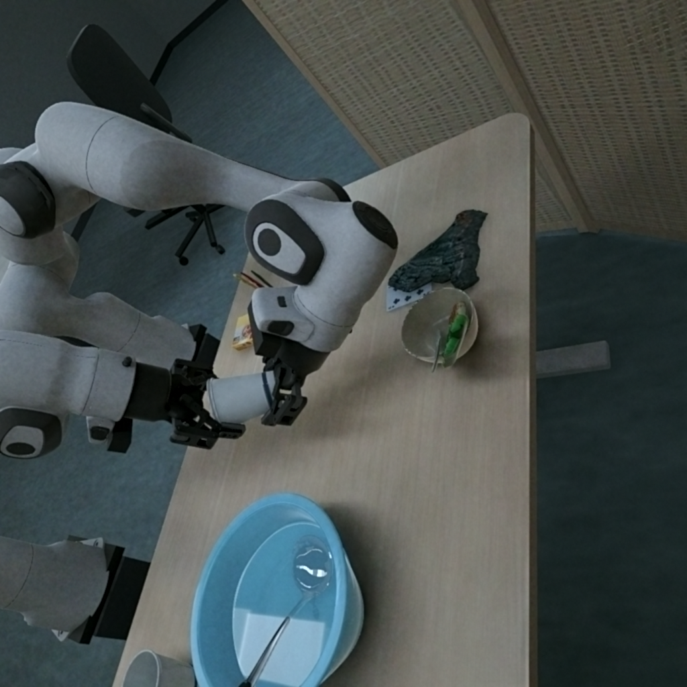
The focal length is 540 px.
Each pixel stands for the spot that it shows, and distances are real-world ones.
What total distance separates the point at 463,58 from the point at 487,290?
0.705m

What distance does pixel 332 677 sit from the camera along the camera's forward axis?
658 mm

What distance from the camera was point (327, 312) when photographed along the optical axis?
64.9cm

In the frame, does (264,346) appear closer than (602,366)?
Yes

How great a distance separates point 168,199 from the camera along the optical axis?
70.6 centimetres

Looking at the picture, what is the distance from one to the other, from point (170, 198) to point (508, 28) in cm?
82.5

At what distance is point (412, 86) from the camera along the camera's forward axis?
4.375 ft

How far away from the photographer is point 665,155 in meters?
1.151

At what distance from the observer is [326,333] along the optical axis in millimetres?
665

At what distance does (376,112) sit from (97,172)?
0.977 m

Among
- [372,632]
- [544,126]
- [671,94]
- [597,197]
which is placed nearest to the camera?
[372,632]

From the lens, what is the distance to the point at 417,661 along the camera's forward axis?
0.606m

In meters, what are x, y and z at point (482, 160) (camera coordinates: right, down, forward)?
(0.246, -0.324, 0.945)

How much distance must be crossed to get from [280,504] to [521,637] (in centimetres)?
32.7

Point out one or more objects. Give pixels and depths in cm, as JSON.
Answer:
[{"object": "paper cup", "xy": [235, 408], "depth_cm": 74.3}, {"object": "green snack bag", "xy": [453, 339], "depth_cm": 63.7}, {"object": "silver ladle", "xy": [261, 663], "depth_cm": 63.8}, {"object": "dark crumpled cloth", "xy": [455, 244], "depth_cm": 86.3}]

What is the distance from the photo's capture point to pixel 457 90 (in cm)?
129.8

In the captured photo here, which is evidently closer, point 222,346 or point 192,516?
point 192,516

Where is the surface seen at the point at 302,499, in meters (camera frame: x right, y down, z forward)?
(-0.054, 0.203, 0.696)
